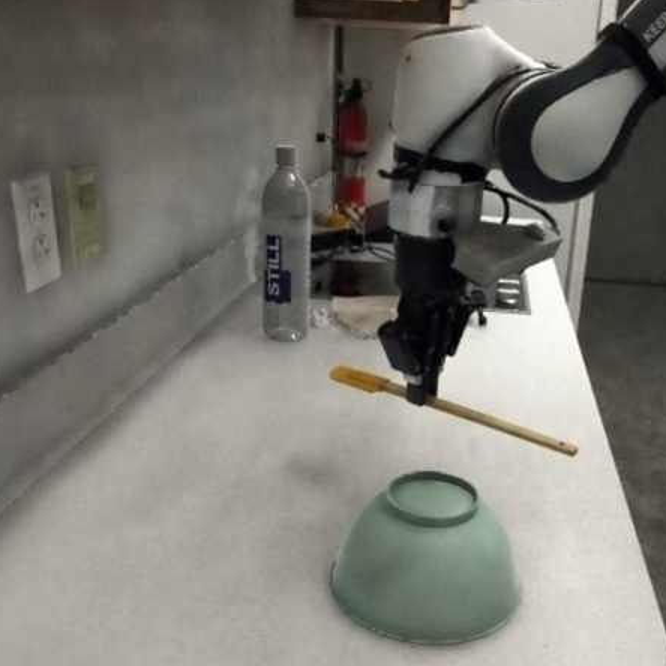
**What distance separates the wooden-handled utensil at pixel (461, 411) from the camera?
A. 0.147 metres
B. 0.258 metres
C. 0.453 metres
D. 0.797 metres**
D. 0.797 metres

**Estimate how far from the lens the light green bowl at pixel (402, 554) is.
A. 0.618 metres
B. 1.063 metres
C. 1.828 metres
D. 0.360 metres**
A. 0.618 metres

**The fire extinguisher at pixel (348, 159): more than 0.88 metres from the lens or not?
A. Yes
B. No**
A. Yes

**Pixel (111, 639) or the clear water bottle at pixel (288, 324): which one is farther away from the camera?
A. pixel (111, 639)
B. the clear water bottle at pixel (288, 324)**
B. the clear water bottle at pixel (288, 324)

**Hey, which is nearer the camera, pixel (191, 251) or pixel (63, 302)?
A. pixel (63, 302)
B. pixel (191, 251)**
A. pixel (63, 302)

